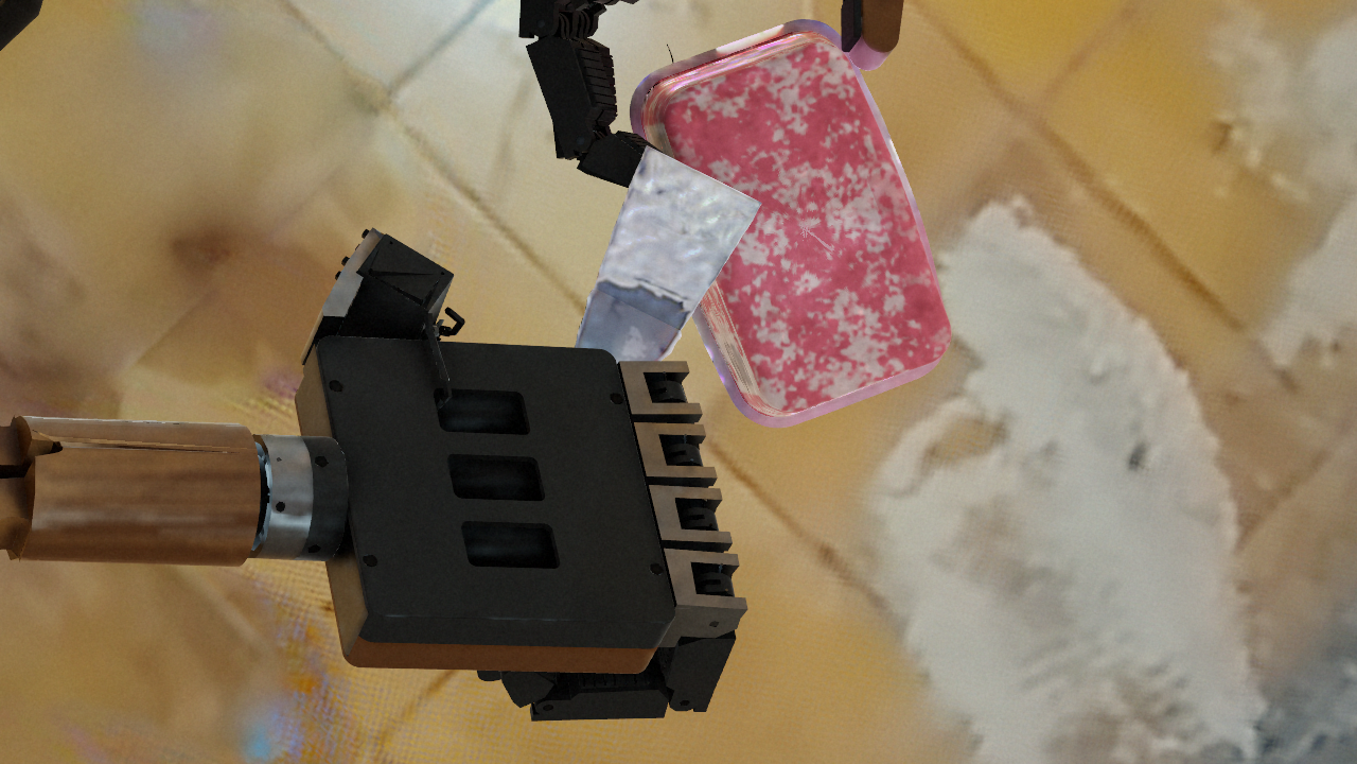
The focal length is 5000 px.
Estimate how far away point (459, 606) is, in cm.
177.9
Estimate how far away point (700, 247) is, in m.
1.98
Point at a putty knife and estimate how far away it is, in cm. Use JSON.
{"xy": [687, 230], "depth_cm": 198.3}
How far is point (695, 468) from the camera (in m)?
1.85
